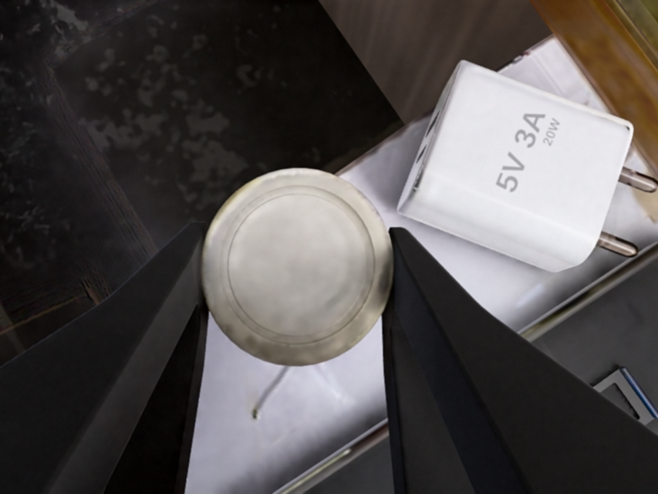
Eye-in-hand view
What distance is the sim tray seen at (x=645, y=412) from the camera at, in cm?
Around 17.7 cm.

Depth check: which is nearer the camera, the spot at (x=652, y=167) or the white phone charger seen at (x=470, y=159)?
The white phone charger seen at (x=470, y=159) is closer.

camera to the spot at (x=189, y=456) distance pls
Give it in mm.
Close to 105 mm.

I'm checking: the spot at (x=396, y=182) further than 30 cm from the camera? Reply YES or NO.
NO.

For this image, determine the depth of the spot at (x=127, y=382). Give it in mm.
It's roughly 67 mm from the lens.

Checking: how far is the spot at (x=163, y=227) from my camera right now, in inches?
The depth is 36.0 in.

